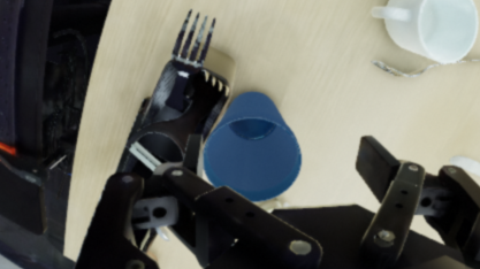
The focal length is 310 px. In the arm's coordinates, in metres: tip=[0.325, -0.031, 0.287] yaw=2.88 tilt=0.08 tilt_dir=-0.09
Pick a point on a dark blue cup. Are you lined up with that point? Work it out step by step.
Dark blue cup: pixel (268, 167)
Going straight down, the gripper lands at: (266, 69)
Gap right in the picture ≈ 0.005 m
Gap up in the picture ≈ -0.088 m
Picture right, in the arm's axes = (cos(yaw), sin(yaw)) = (cos(2.88), sin(2.88)) = (-0.966, 0.259)
Picture up, in the arm's axes = (-sin(yaw), cos(yaw)) = (-0.259, -0.966)
Move = gap right × picture right + gap up × picture up = 0.005 × (-0.966, 0.259) + (-0.088) × (-0.259, -0.966) = (0.018, 0.086) m
New position = tip + move = (0.325, -0.031) + (0.018, 0.086) = (0.343, 0.055) m
Length of the move = √(0.018² + 0.086²) = 0.088 m
Lined up (within 0.02 m)? 0.088 ≥ 0.02, so no
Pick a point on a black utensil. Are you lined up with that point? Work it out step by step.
Black utensil: pixel (169, 128)
Going straight down, the gripper lands at: (266, 69)
Gap right in the picture ≈ -0.088 m
Gap up in the picture ≈ -0.034 m
Picture right, in the arm's axes = (cos(yaw), sin(yaw)) = (cos(2.88), sin(2.88)) = (-0.966, 0.259)
Picture up, in the arm's axes = (-sin(yaw), cos(yaw)) = (-0.259, -0.966)
Move = gap right × picture right + gap up × picture up = -0.088 × (-0.966, 0.259) + (-0.034) × (-0.259, -0.966) = (0.094, 0.010) m
New position = tip + move = (0.325, -0.031) + (0.094, 0.010) = (0.419, -0.021) m
Length of the move = √(0.094² + 0.010²) = 0.095 m
Lined up (within 0.02 m)? 0.095 ≥ 0.02, so no
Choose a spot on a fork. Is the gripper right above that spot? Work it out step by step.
Fork: pixel (191, 69)
Going straight down, the gripper lands at: (266, 69)
Gap right in the picture ≈ -0.065 m
Gap up in the picture ≈ 0.022 m
Picture right, in the arm's axes = (cos(yaw), sin(yaw)) = (cos(2.88), sin(2.88)) = (-0.966, 0.259)
Picture up, in the arm's axes = (-sin(yaw), cos(yaw)) = (-0.259, -0.966)
Move = gap right × picture right + gap up × picture up = -0.065 × (-0.966, 0.259) + 0.022 × (-0.259, -0.966) = (0.057, -0.038) m
New position = tip + move = (0.325, -0.031) + (0.057, -0.038) = (0.382, -0.069) m
Length of the move = √(0.057² + (-0.038)²) = 0.069 m
Lined up (within 0.02 m)? 0.069 ≥ 0.02, so no
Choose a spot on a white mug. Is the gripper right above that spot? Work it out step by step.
White mug: pixel (420, 8)
Going straight down, the gripper lands at: (266, 69)
Gap right in the picture ≈ 0.135 m
Gap up in the picture ≈ 0.085 m
Picture right, in the arm's axes = (cos(yaw), sin(yaw)) = (cos(2.88), sin(2.88)) = (-0.966, 0.259)
Picture up, in the arm's axes = (-sin(yaw), cos(yaw)) = (-0.259, -0.966)
Move = gap right × picture right + gap up × picture up = 0.135 × (-0.966, 0.259) + 0.085 × (-0.259, -0.966) = (-0.152, -0.047) m
New position = tip + move = (0.325, -0.031) + (-0.152, -0.047) = (0.173, -0.078) m
Length of the move = √((-0.152)² + (-0.047)²) = 0.159 m
Lined up (within 0.02 m)? 0.159 ≥ 0.02, so no
